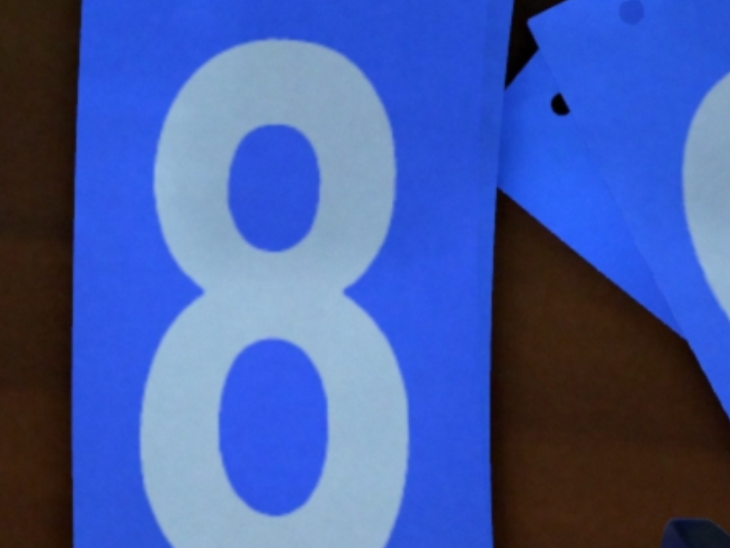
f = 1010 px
range to point (307, 414) = 0.193 m
point (62, 120) depth value = 0.197 m
estimated depth of the blue card seen at (290, 300) = 0.194 m
camera-to-point (60, 379) distance = 0.196 m
